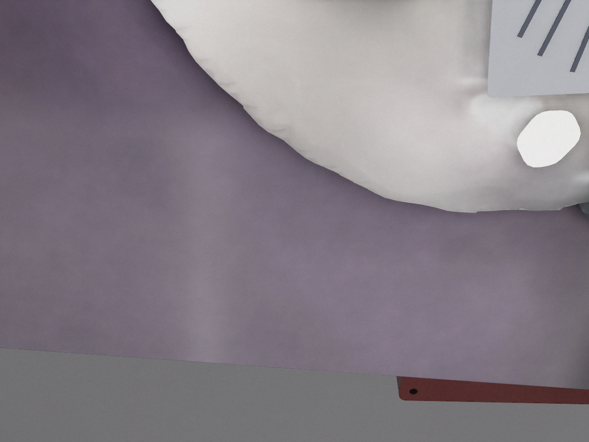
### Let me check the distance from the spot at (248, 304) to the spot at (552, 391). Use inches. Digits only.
31.3

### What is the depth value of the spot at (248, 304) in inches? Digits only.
12.8

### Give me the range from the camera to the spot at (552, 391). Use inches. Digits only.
38.2

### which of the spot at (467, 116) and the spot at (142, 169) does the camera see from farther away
spot at (142, 169)

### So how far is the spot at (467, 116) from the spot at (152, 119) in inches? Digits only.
5.0

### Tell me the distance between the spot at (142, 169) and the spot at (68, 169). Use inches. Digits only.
1.3

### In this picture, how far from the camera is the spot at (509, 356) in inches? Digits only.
13.4

